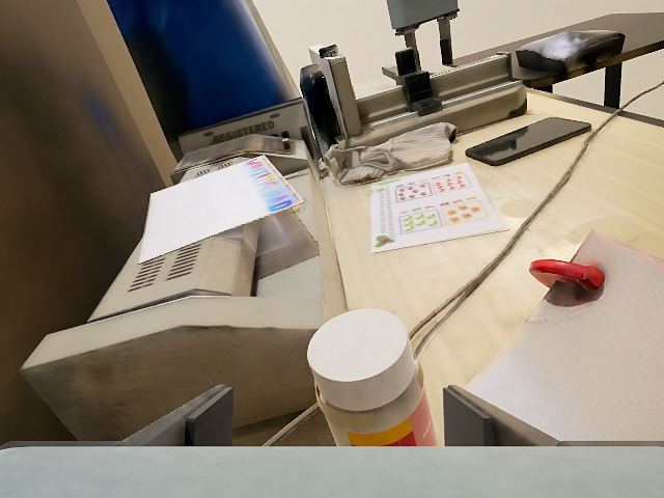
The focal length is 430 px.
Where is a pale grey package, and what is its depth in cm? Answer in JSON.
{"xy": [558, 47], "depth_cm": 90.3}
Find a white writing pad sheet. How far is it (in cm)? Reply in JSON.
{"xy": [253, 193], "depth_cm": 44.0}
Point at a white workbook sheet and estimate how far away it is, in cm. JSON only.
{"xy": [462, 199], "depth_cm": 54.7}
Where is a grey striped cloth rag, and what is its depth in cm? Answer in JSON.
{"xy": [346, 169], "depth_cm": 71.9}
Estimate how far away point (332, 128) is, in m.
0.77
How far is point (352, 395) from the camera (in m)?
0.20
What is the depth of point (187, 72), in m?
0.71
